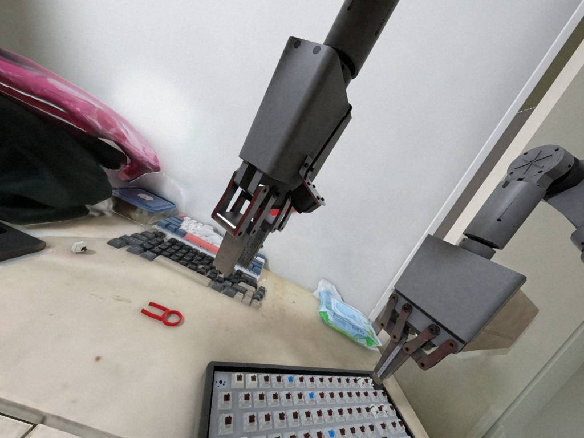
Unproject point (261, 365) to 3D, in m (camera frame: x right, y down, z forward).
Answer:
(-0.042, 0.203, 0.255)

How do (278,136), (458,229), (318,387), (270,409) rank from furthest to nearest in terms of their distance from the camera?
1. (458,229)
2. (318,387)
3. (270,409)
4. (278,136)

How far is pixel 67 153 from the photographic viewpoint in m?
0.296

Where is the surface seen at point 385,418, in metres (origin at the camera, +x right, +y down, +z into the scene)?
(0.146, 0.314, 0.288)

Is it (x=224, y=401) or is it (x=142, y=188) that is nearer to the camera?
(x=224, y=401)

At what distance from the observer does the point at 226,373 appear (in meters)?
0.229

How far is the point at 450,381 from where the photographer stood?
25.26 inches

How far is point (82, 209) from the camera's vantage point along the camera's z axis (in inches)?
13.90

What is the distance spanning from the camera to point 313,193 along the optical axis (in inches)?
6.64

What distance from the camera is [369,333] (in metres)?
0.481

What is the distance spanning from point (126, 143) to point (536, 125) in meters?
1.023

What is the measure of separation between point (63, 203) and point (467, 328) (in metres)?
0.627

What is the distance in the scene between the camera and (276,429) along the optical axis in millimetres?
207

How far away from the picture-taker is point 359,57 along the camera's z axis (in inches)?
5.97

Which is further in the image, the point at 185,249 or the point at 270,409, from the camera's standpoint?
the point at 185,249

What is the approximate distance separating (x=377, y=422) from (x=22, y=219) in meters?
0.603

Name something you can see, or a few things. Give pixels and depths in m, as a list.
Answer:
- white blue keyboard (173, 227): 0.461 m
- beige space bar keycap (173, 264): 0.374 m
- blue green wet wipes pack (332, 313): 0.483 m
- tissue (326, 287): 0.582 m

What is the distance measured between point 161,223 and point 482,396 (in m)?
1.220
